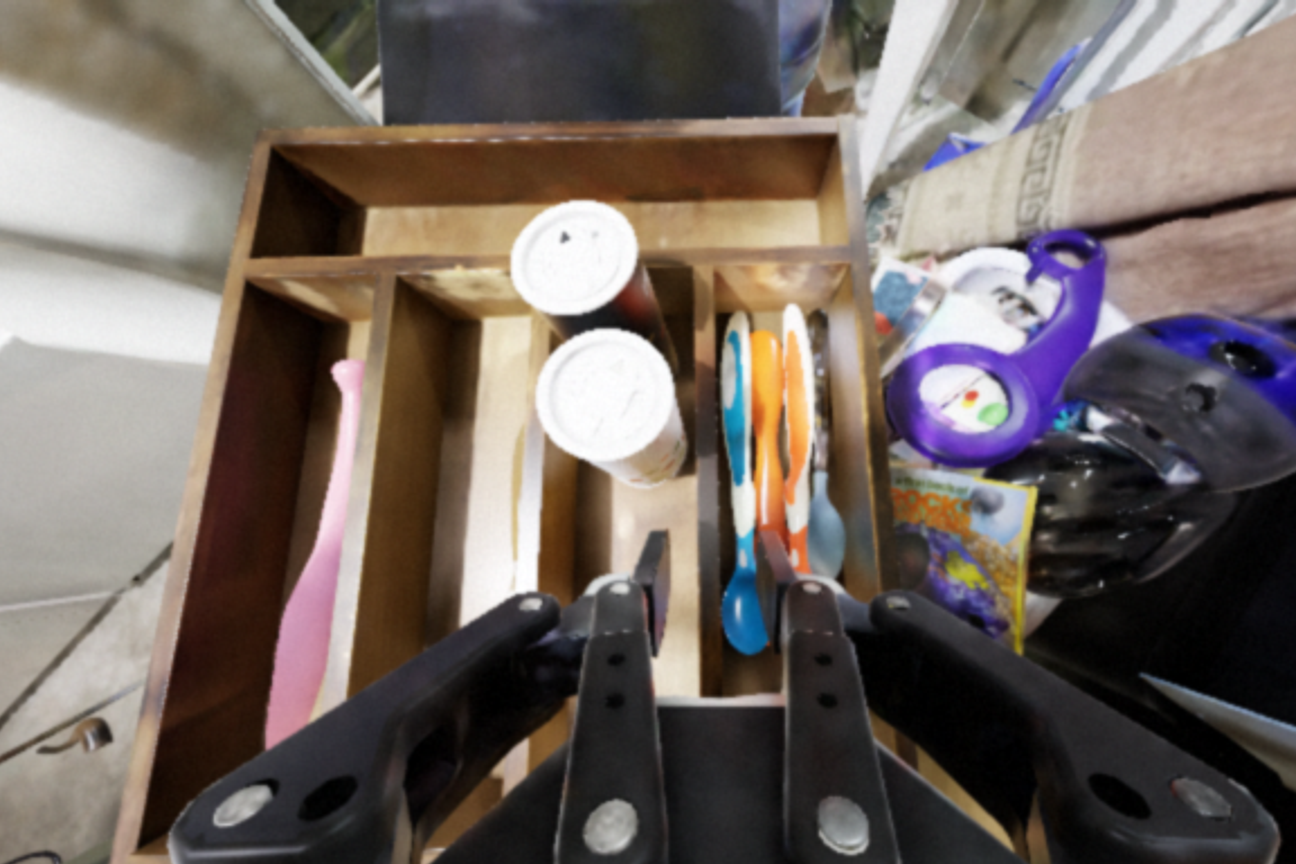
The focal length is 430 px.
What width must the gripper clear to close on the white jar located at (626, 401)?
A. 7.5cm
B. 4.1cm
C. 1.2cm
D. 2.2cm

B

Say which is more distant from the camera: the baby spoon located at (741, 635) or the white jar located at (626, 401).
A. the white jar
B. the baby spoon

B

